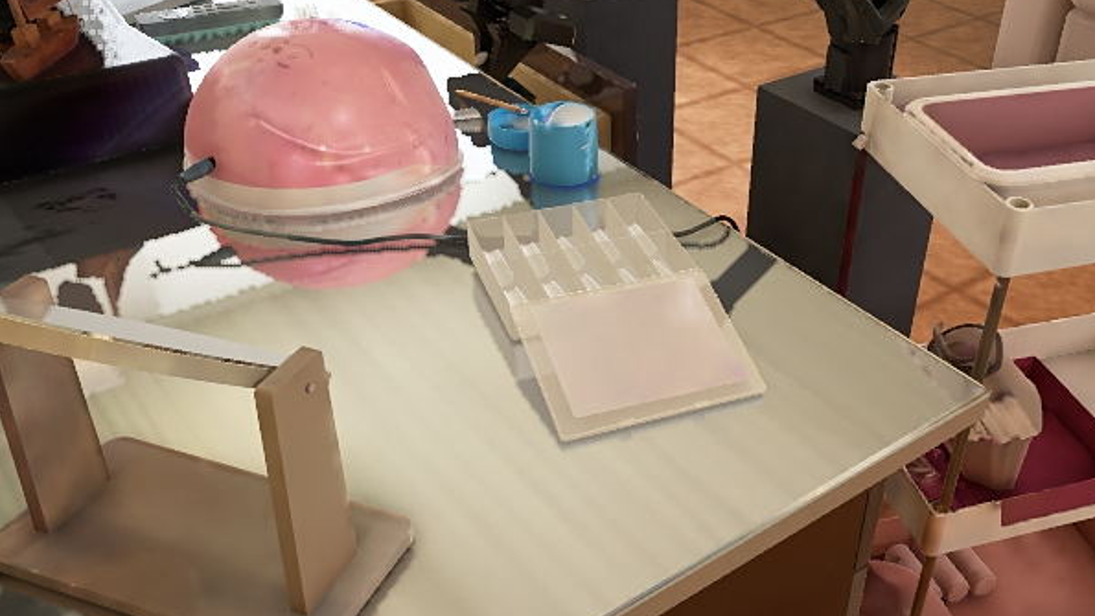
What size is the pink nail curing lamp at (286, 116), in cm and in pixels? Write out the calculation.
Physical span ≈ 19.8 cm
Endpoints: (185, 116), (450, 116)
Span in the image = 450 - 185 = 265 px
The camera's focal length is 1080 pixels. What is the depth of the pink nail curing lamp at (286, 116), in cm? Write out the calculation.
Distance from the camera = focal length × physical span / span in the image = 1080 × 19.8 / 265 = 80.7 cm
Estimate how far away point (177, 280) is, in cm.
75.7
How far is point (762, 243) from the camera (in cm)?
116.9
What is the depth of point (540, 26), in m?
1.090
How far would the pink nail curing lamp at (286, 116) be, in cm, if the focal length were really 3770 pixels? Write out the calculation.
Distance from the camera = focal length × physical span / span in the image = 3770 × 19.8 / 265 = 281.7 cm
